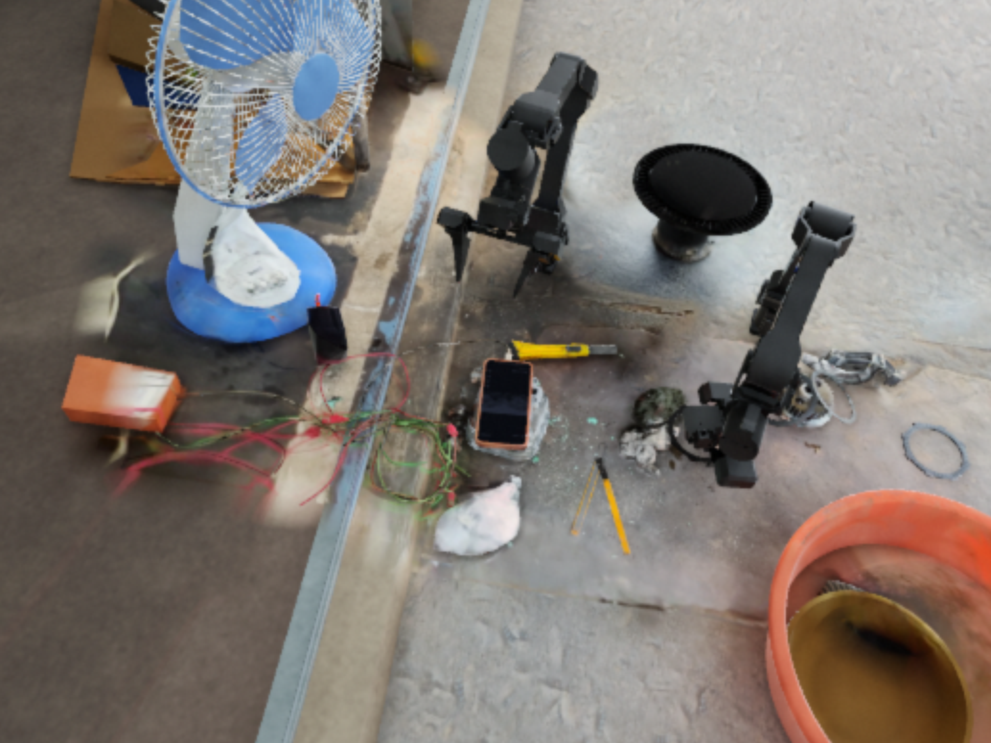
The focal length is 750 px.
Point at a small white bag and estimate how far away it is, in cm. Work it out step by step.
Location: (468, 521)
Endpoints: (435, 549), (519, 503)
Apparent size = sqrt((519 - 435)^2 + (549 - 503)^2) = 96 px
Real size ≈ 15.0 cm
Distance from the camera = focal length * real size / apparent size = 750 * 15.0 / 96 = 117.2 cm
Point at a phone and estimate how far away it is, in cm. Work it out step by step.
Location: (507, 393)
Endpoints: (479, 402), (530, 406)
Apparent size = sqrt((530 - 479)^2 + (406 - 402)^2) = 51 px
Real size ≈ 8.1 cm
Distance from the camera = focal length * real size / apparent size = 750 * 8.1 / 51 = 119.1 cm
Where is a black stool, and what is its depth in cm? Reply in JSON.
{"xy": [706, 205], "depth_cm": 147.9}
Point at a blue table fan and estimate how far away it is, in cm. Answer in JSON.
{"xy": [215, 255], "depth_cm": 123.4}
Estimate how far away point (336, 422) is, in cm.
115.5
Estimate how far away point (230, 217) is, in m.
1.215
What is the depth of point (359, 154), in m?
1.495
